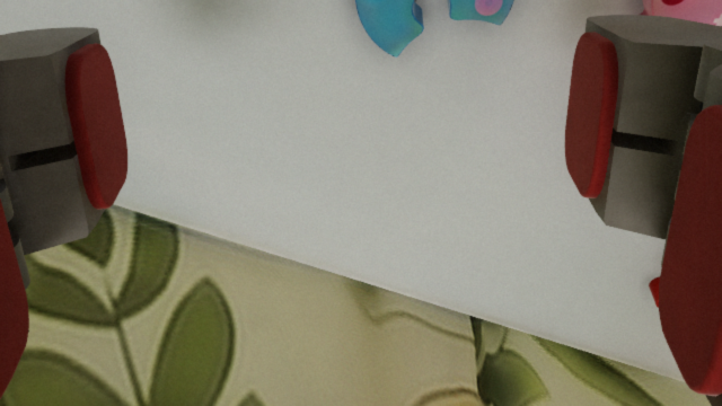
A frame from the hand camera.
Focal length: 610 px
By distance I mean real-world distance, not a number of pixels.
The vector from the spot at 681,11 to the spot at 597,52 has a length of 3.9 inches.
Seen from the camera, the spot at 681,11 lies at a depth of 7.5 inches.
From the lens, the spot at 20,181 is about 4.1 inches away.
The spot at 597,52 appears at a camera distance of 4.5 inches.
